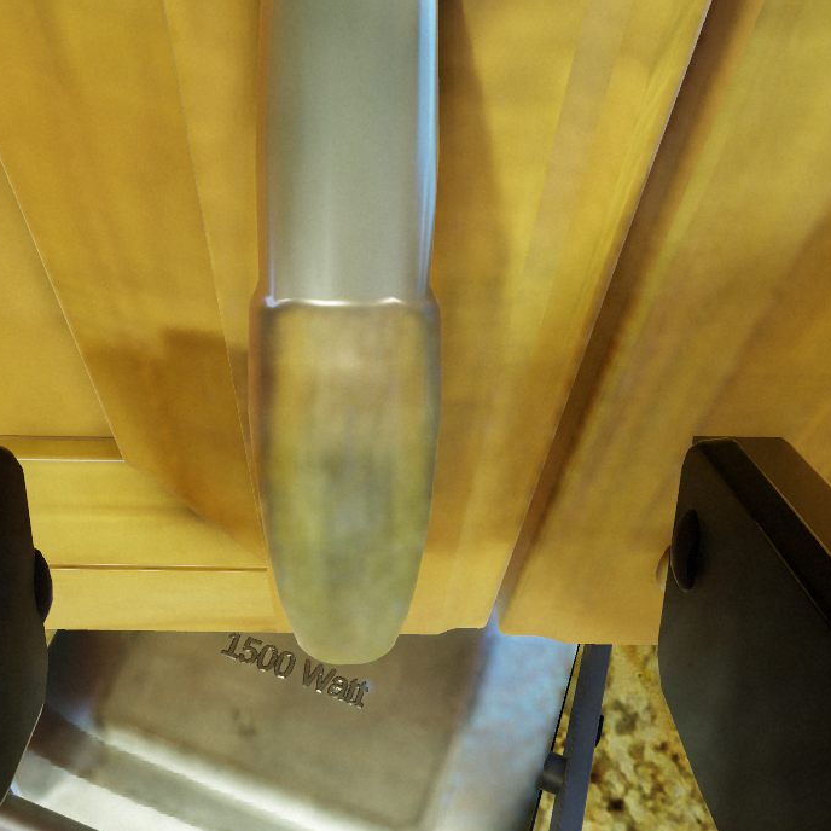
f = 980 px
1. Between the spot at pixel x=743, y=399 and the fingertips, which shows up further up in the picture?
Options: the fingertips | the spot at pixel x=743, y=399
the spot at pixel x=743, y=399
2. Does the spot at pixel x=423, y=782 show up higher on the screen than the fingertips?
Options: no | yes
no
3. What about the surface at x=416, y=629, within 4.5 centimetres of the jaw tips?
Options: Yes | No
No
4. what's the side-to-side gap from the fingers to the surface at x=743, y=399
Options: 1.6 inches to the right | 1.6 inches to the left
1.6 inches to the right
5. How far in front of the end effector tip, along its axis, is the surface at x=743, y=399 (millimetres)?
30 millimetres.
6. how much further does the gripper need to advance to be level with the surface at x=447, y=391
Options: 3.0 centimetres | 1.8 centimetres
3.0 centimetres
